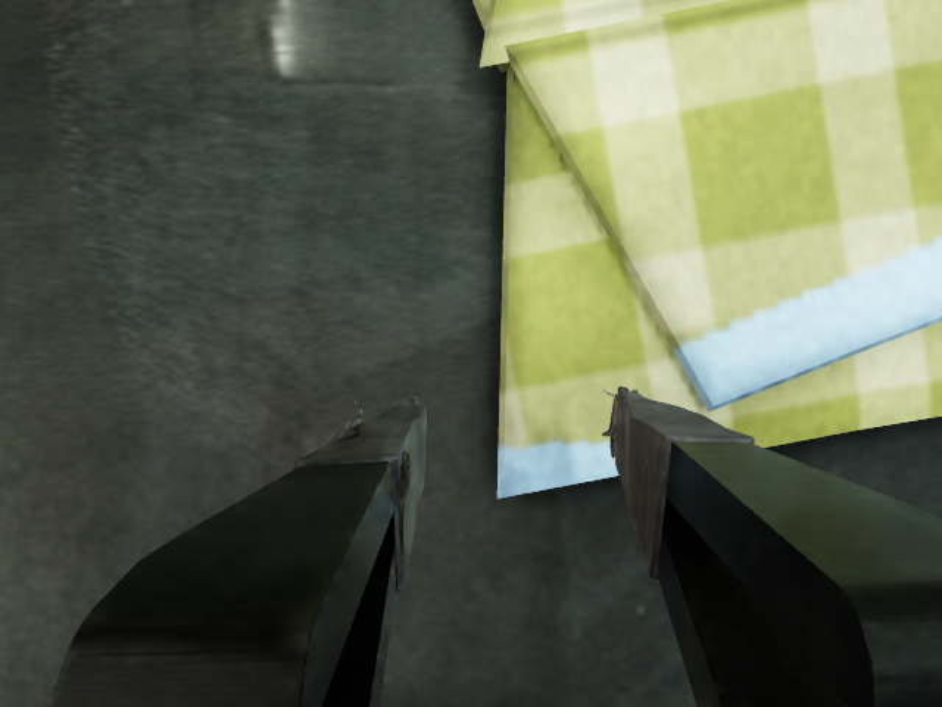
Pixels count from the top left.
(1) Give me the side offset to the surface at (576, 106), measured from the fingertips. (Unit: centimetres) Digits only. Positive means right.
Solution: 1.3
(2) Give me the side offset to the surface at (311, 293), measured from the fingertips. (Unit: centimetres) Digits only. Use signs: + is right.
Solution: -4.0
(3) Give me the side offset to the surface at (452, 480), measured from the fingertips. (Unit: centimetres) Digits only. Use signs: + is right.
Solution: -1.1
(4) Measured only along the gripper's pointing direction, how far away from the fingertips is the surface at (576, 106) (centimetres)? Digits only.
Solution: 4.2
(5) Project the fingertip-to-surface at (311, 293) vector onto the approach axis: how long is it (centimetres)? Digits only.
Solution: 4.1
(6) If I'm looking through this camera, how far away is the surface at (452, 480) (centimetres)? Digits only.
Solution: 18.5
